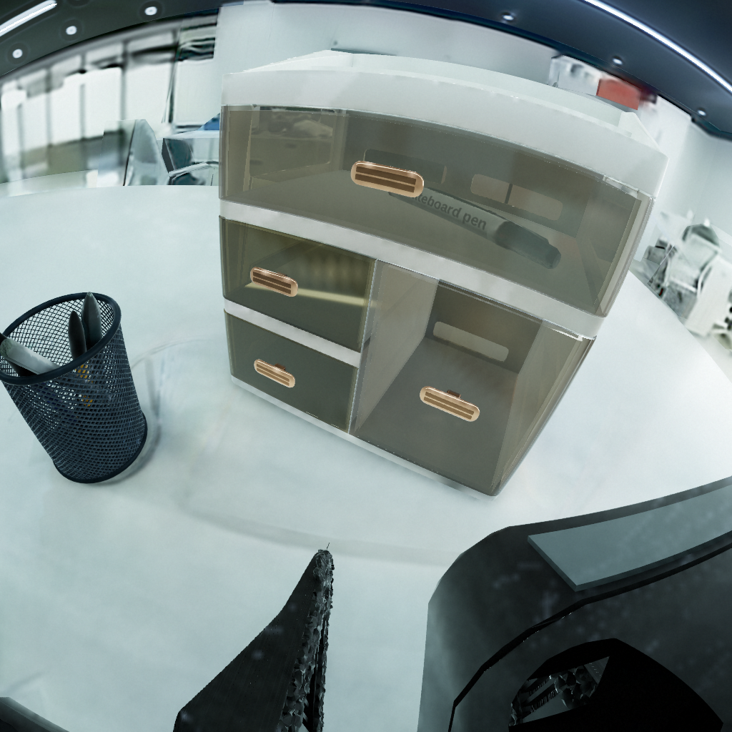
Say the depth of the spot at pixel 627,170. 4.1 inches
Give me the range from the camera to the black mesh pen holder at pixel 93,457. 7.1 inches
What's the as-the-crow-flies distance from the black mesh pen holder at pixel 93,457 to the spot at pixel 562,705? 9.7 inches
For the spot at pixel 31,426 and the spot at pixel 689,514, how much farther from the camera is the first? 5.3 inches
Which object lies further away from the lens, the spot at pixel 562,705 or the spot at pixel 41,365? the spot at pixel 41,365
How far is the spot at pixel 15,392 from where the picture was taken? 5.3 inches
